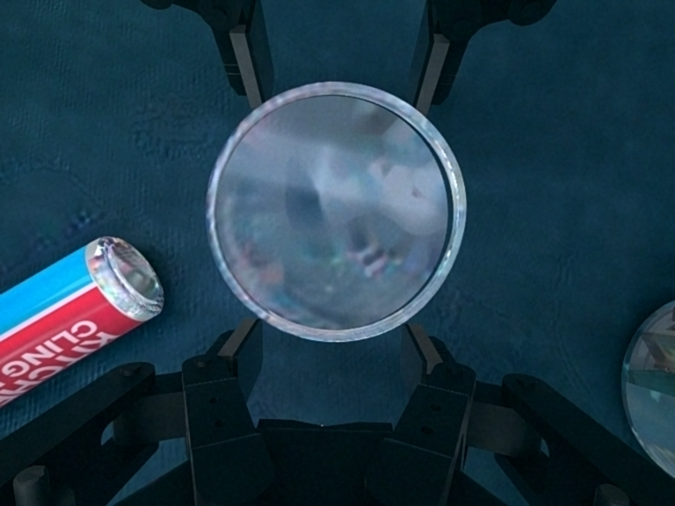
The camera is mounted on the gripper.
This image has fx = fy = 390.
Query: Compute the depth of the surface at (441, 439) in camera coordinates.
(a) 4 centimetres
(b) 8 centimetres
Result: b
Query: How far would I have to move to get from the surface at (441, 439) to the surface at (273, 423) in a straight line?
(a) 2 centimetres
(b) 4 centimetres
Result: b
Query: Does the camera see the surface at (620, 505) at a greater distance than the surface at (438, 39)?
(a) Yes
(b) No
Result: b
